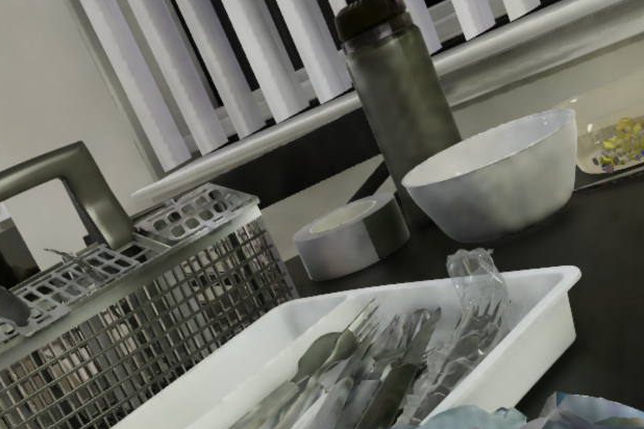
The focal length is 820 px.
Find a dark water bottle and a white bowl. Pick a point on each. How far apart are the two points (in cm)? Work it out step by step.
Dark water bottle: at (395, 50), depth ≈ 83.8 cm
White bowl: at (526, 172), depth ≈ 68.6 cm
Gap across the image ≈ 17.6 cm
Depth gap = 83.8 - 68.6 = 15.2 cm
Distance = √(gap across the image² + depth gap²) = √(17.6² + 15.2²) = 23.3 cm
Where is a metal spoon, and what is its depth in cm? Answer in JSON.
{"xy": [2, 305], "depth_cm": 61.7}
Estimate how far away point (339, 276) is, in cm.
87.3
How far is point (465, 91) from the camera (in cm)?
107.3
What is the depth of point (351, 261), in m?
0.861
